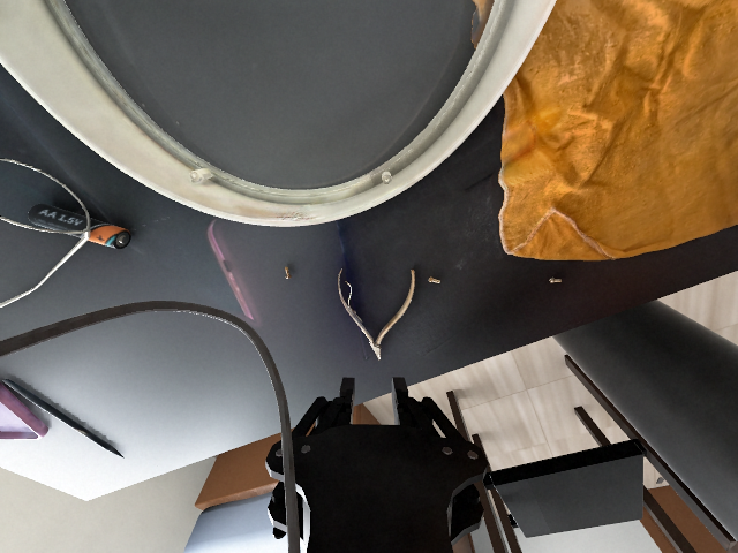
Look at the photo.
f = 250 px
depth of the metal nippers near (389, 325)
Use cm. Answer in JSON.
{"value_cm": 20.2}
Depth to the dark pointed rod near (67, 419), please. Use cm. Answer in JSON.
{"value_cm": 26.9}
Compared to point (22, 492), how much farther from the lens is point (159, 502)? Use cm. Answer in JSON.
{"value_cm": 34.5}
Which one is closer to the lens, point (438, 466) or point (574, 523), in this image? Answer in JSON.
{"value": "point (438, 466)"}
Which sits further from the lens, point (348, 386) or point (326, 439)? Answer in JSON.
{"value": "point (348, 386)"}
If I'm looking through this camera, how far away is point (633, 80)? Use cm. Answer in JSON.
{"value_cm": 12.6}
Could you work out the distance between the dark pointed rod near (67, 419) and the metal nippers near (389, 325)? Use cm. Answer in JSON.
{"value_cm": 36.5}
